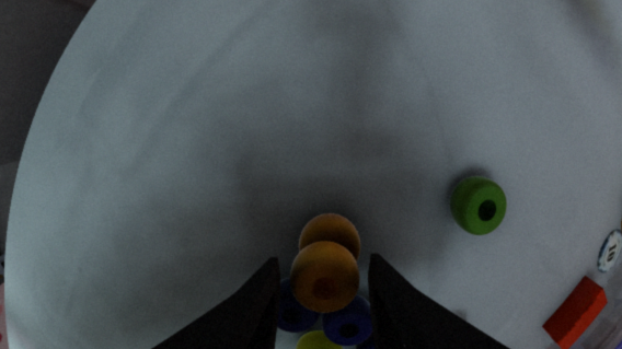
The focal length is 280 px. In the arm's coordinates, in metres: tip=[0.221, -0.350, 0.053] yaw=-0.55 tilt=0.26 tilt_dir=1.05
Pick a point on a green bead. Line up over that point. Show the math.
Green bead: at (487, 201)
Where the gripper would land: (324, 241)
Error right in the picture ~ 0.082 m
Error up in the picture ~ 0.023 m
Picture right, in the arm's axes = (cos(yaw), sin(yaw)) = (cos(-0.55), sin(-0.55)) = (0.853, -0.523)
Picture up, in the arm's axes = (-sin(yaw), cos(yaw)) = (0.523, 0.853)
Move = error right * picture right + error up * picture up = 0.082 * (0.853, -0.523) + 0.023 * (0.523, 0.853) = (0.082, -0.023) m
New position = tip + move = (0.221, -0.350) + (0.082, -0.023) = (0.303, -0.373) m
Distance to move = sqrt(0.082**2 + (-0.023)**2) = 0.085 m
Lined up to begin with (within 0.02 m)? 0.085 >= 0.02, so no
